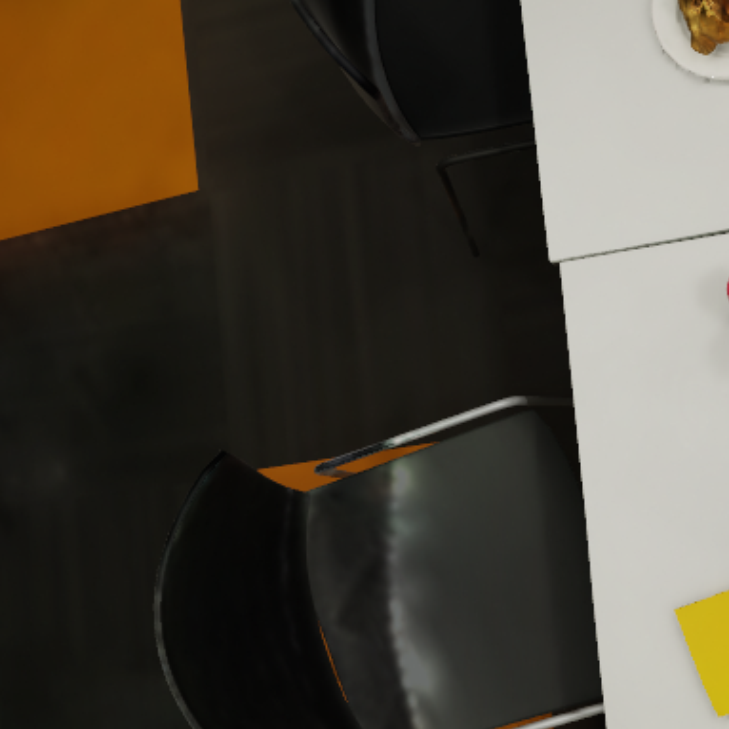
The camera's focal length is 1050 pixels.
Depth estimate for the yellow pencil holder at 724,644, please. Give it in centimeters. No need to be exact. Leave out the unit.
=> 109
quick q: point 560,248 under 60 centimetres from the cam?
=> No
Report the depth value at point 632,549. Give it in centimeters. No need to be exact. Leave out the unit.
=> 114
